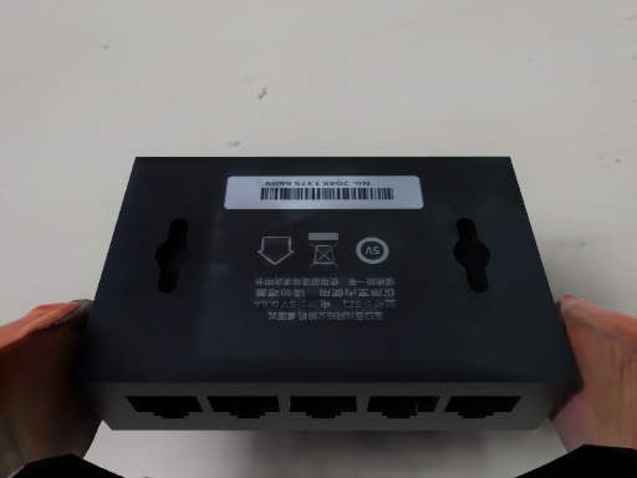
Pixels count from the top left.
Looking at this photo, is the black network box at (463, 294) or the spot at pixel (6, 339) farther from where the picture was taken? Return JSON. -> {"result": "black network box at (463, 294)"}
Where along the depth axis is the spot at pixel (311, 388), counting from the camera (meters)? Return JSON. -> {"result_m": 0.091}
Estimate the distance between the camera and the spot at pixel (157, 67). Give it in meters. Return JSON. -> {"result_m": 0.227}
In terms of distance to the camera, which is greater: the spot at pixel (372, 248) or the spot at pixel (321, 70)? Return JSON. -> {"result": "spot at pixel (321, 70)"}
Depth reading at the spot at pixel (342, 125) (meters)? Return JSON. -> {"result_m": 0.201}
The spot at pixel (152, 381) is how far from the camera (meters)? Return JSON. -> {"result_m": 0.089}
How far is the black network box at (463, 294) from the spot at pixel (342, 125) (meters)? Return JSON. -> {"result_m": 0.116}
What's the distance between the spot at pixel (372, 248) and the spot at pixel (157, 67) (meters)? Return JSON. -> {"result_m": 0.161}
